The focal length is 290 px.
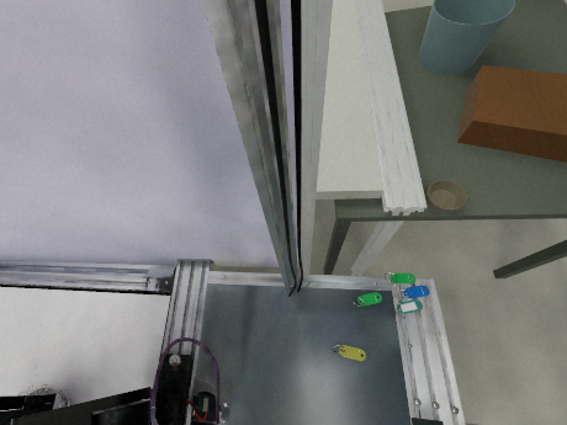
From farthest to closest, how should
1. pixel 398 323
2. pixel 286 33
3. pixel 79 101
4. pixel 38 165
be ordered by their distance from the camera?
pixel 398 323, pixel 38 165, pixel 79 101, pixel 286 33

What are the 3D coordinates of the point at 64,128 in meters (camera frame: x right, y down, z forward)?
(-0.237, -0.090, 0.270)

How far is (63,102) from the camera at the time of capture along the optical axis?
240mm

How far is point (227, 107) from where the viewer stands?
0.259m

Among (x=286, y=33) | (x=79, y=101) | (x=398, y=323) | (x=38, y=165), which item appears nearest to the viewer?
(x=286, y=33)

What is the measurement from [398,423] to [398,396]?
4.3 cm

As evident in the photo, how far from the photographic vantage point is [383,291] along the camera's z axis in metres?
0.680

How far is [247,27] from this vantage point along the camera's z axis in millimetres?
133

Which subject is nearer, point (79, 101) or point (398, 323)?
point (79, 101)

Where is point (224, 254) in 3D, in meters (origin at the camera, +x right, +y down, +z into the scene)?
(-0.155, 0.097, 0.680)

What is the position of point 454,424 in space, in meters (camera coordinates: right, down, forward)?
(0.288, 0.379, 0.593)

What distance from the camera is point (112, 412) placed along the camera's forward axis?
258 mm

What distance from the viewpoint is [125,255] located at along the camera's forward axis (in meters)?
0.704

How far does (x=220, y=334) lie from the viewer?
0.645 metres

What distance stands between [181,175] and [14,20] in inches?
8.43

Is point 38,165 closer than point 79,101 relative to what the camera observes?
No

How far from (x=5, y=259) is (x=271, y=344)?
2.792 feet

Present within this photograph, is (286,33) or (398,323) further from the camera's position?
(398,323)

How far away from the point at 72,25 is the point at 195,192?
0.247 metres

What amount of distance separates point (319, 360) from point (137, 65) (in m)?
0.614

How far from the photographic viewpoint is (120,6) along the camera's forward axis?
17.2 cm

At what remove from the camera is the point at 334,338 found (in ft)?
2.106

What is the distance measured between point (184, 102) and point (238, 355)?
1.826 ft
